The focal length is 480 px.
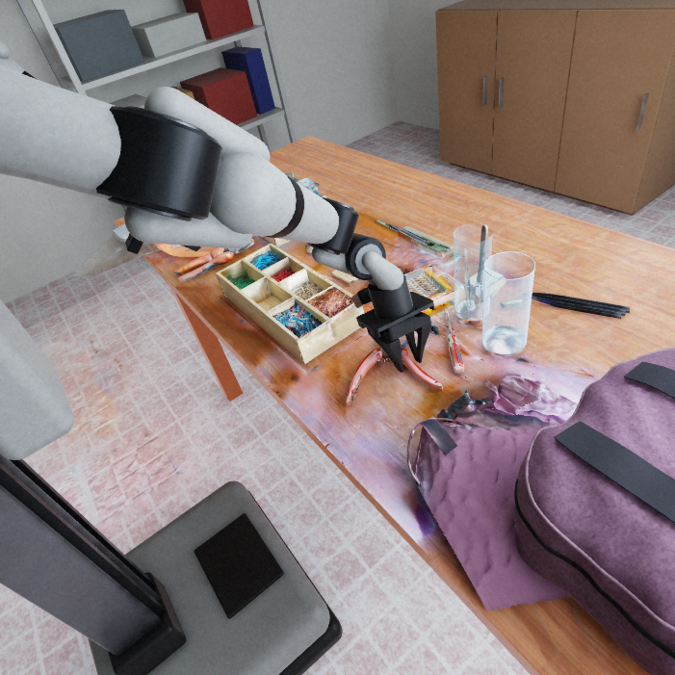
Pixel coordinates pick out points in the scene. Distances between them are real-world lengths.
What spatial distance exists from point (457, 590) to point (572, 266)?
61.5 centimetres

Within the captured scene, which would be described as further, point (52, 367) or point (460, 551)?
point (52, 367)

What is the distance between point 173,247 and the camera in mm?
1180

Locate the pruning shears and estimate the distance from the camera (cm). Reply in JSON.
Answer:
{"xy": [372, 355], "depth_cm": 77.2}

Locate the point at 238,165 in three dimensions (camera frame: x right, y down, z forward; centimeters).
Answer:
(-8.1, -14.1, 38.6)

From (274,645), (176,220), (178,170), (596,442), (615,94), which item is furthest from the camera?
(615,94)

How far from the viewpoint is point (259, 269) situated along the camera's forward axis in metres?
0.967

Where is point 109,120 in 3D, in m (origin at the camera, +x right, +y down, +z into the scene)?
(-0.158, -0.151, 0.328)

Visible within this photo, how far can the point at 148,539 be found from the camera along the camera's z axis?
49.03 inches

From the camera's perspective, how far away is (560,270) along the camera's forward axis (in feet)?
2.857

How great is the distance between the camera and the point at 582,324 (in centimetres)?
76.3

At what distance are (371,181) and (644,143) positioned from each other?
1.452 metres

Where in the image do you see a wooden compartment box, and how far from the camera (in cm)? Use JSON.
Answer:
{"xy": [269, 289], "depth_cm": 93.6}

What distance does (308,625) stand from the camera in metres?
1.034

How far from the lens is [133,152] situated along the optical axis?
0.329 m

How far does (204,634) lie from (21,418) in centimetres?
72.4

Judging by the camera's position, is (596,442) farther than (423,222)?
No

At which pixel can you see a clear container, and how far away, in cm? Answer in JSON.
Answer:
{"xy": [504, 298], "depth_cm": 66.2}

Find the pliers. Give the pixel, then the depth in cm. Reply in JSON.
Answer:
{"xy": [224, 254], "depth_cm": 108.2}

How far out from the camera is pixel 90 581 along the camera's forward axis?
32.62 inches

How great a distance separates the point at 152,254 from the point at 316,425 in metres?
0.738
